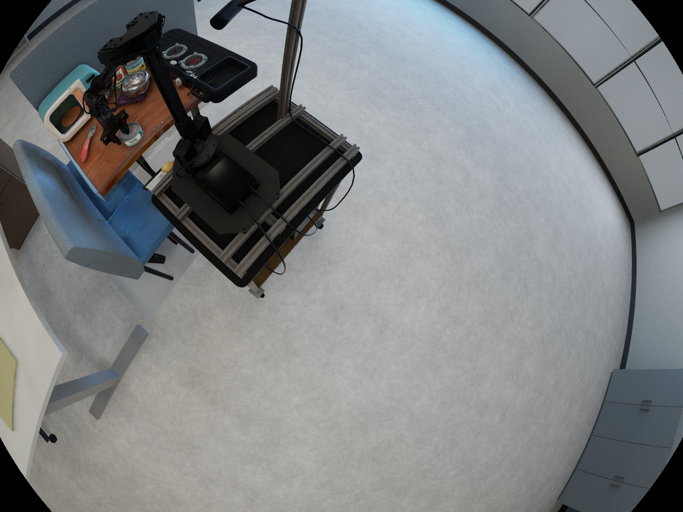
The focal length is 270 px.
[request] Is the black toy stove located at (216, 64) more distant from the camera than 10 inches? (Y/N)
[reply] Y.
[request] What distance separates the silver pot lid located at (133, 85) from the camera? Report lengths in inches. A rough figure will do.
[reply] Around 19 inches.
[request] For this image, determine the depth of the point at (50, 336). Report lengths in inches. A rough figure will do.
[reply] Around 14 inches.
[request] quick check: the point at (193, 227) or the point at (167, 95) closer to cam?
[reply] The point at (167, 95).
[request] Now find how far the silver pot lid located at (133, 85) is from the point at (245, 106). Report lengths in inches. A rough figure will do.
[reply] Around 15 inches.
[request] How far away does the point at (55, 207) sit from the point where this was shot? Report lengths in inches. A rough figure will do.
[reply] Around 14 inches.
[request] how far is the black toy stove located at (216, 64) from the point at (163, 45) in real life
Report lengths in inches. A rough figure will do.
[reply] Around 11 inches.
